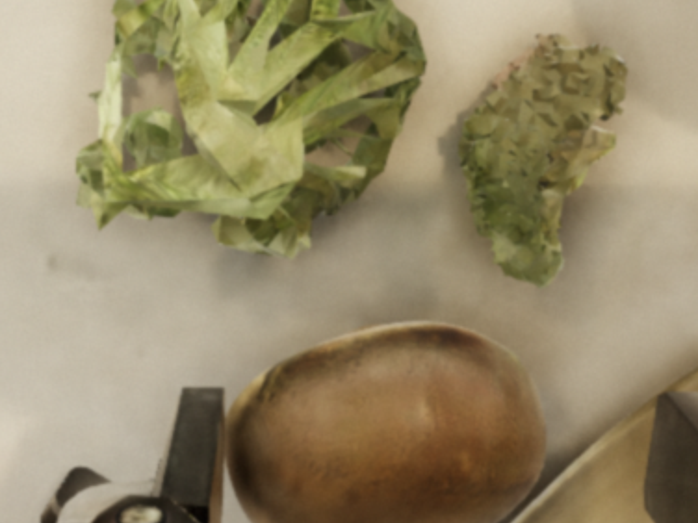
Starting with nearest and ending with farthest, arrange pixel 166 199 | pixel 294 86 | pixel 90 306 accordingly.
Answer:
pixel 166 199 → pixel 294 86 → pixel 90 306

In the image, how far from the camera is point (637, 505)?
0.189m

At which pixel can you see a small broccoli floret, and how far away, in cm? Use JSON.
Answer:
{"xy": [496, 158], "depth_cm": 15.5}

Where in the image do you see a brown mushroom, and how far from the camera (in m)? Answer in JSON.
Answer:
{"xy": [405, 436], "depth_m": 0.149}

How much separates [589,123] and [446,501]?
61mm

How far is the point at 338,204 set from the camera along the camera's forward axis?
175 mm

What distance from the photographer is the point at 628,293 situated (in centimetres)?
18.4

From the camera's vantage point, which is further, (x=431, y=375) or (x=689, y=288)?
(x=689, y=288)

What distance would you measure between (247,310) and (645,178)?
0.247 ft

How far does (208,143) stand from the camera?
0.144 metres

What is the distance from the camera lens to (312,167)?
0.166m

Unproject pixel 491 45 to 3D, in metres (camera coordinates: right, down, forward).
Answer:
(0.024, -0.037, 0.173)

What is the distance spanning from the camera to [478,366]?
157mm

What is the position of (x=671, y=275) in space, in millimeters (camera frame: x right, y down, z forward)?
(57, 2, 183)

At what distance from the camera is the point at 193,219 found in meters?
0.186

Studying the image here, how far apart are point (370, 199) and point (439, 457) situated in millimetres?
53

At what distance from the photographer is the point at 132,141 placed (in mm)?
168

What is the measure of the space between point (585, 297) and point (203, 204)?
76mm
